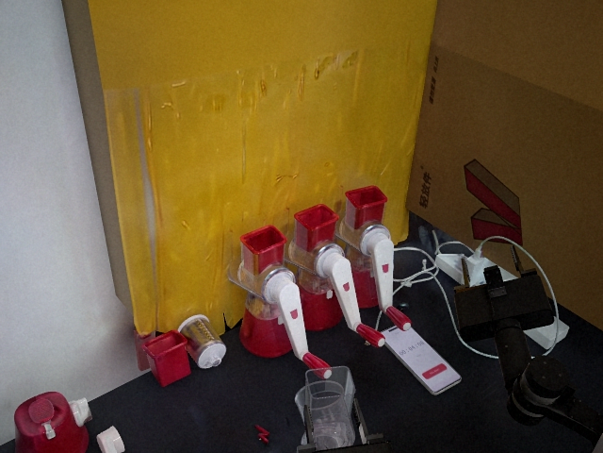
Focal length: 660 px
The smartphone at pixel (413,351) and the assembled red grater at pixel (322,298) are 20 centimeters apart.
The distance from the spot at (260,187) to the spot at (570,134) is 53 centimeters.
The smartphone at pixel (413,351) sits 125 centimeters from the camera.
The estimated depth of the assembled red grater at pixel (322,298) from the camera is 126 centimeters.
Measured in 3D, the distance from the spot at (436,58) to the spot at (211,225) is 53 centimeters.
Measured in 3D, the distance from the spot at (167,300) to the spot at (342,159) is 42 centimeters.
